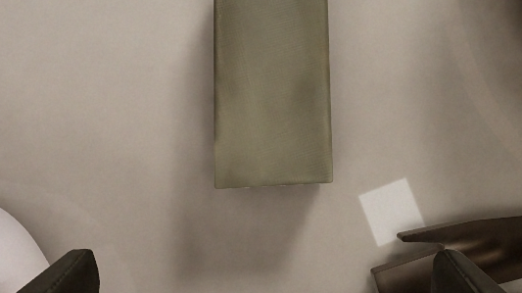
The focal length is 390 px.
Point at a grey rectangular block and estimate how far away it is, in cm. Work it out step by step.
Pixel: (262, 48)
Endpoints: (213, 72), (330, 72)
Apparent size = 330 - 213 = 117 px
True size ≈ 5.2 cm
Depth = focal length · true size / apparent size = 390 · 5.2 / 117 = 17.3 cm
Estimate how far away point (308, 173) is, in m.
0.167
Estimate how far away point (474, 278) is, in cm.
8.3
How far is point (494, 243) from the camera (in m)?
0.184
